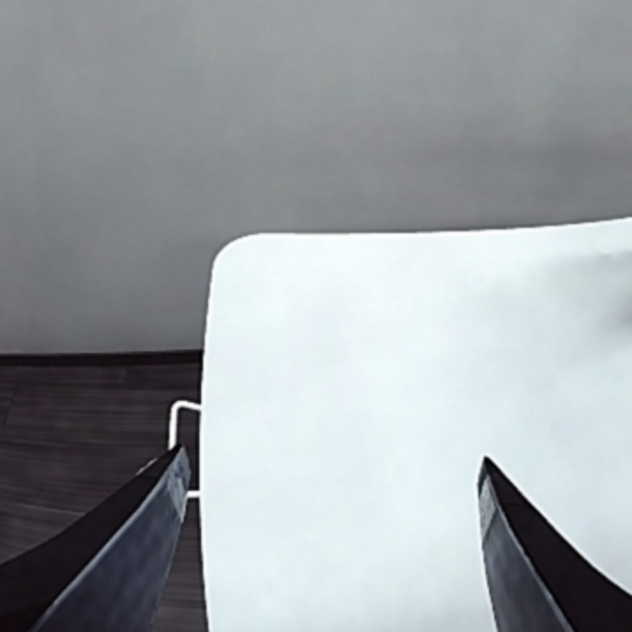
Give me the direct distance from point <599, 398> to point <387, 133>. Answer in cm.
Looks like 58.2 cm.
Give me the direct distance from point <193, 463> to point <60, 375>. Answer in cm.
Looks like 53.7 cm.
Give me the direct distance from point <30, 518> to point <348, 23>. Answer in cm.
Looks like 129.2 cm.
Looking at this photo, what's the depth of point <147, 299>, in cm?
Maybe 98.2 cm.
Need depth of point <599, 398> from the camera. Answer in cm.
Its depth is about 29.9 cm.
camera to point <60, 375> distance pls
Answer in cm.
Estimated at 114.5 cm.
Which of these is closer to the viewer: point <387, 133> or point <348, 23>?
Point <348, 23>, I think.
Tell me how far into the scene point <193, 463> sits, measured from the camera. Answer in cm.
Around 97.2 cm.
